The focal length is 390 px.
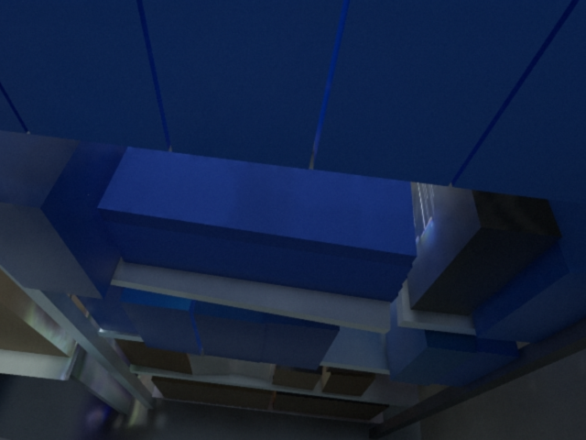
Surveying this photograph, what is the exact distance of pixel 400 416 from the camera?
1365 millimetres

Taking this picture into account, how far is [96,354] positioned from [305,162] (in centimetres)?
91.8

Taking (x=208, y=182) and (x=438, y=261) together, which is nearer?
(x=208, y=182)

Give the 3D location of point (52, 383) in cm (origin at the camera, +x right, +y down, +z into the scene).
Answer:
(-104.0, 70.7, 167.1)

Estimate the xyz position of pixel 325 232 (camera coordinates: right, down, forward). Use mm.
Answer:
(47, 18, 575)

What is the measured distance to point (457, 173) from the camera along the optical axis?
0.389m

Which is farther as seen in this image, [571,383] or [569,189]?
[571,383]

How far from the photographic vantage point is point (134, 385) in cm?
132.1

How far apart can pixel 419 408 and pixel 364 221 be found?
2.927 feet

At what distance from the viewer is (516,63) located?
0.287 m

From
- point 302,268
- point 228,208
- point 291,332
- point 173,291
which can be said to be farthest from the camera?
point 291,332

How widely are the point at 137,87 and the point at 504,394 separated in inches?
51.43

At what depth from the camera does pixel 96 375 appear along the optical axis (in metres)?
1.273

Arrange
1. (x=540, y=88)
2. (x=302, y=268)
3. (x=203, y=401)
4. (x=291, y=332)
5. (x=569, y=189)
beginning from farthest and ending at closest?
(x=203, y=401) → (x=291, y=332) → (x=302, y=268) → (x=569, y=189) → (x=540, y=88)

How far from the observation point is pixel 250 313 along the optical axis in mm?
763

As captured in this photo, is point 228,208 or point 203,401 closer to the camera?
point 228,208

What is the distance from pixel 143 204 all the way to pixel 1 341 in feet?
2.328

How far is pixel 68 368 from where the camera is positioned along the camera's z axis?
1020 millimetres

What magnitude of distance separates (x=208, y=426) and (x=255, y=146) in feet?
5.304

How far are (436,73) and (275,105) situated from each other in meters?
0.127

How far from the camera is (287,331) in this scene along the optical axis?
78.2cm

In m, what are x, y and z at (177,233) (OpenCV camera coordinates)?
(-0.175, 0.020, 0.590)

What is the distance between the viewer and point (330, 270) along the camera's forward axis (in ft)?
2.071
